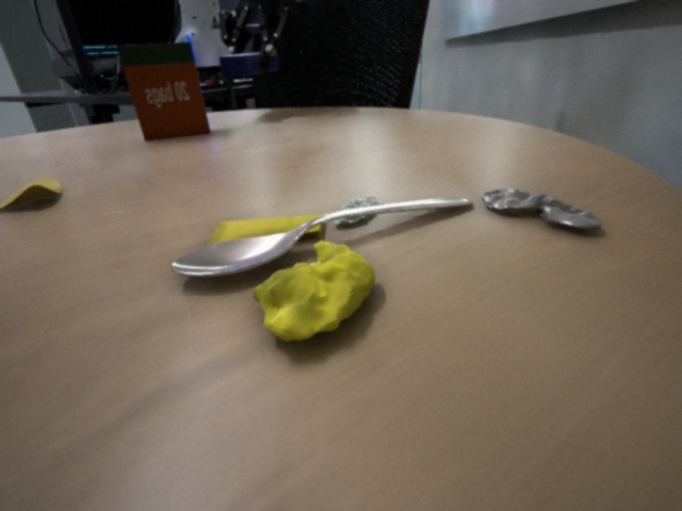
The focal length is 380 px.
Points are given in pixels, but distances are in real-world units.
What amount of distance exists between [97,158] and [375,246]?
0.416 m

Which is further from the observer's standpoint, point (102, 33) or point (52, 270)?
point (102, 33)

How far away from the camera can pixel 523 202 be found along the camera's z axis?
23.1 centimetres

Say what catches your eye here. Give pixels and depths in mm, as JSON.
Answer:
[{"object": "potato crisp", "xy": [35, 188], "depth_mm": 296}, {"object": "metal spoon", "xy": [256, 254], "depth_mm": 198}]

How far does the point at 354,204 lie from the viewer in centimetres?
25.6

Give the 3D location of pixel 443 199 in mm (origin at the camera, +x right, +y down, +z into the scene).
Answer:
(68, -37, 250)

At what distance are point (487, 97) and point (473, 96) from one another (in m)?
0.166

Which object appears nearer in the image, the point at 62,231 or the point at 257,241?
the point at 257,241

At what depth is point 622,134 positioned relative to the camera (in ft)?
1.930

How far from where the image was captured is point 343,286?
149mm

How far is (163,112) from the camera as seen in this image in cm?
52.6

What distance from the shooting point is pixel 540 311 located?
149 mm

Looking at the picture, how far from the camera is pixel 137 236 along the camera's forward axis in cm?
23.7

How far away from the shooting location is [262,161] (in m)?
0.393

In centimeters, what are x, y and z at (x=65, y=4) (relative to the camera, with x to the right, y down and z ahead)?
(-74.2, -67.6, 101.2)

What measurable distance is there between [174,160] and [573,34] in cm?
76.6

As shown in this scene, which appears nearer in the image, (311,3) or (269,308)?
(269,308)

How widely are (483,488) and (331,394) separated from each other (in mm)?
48
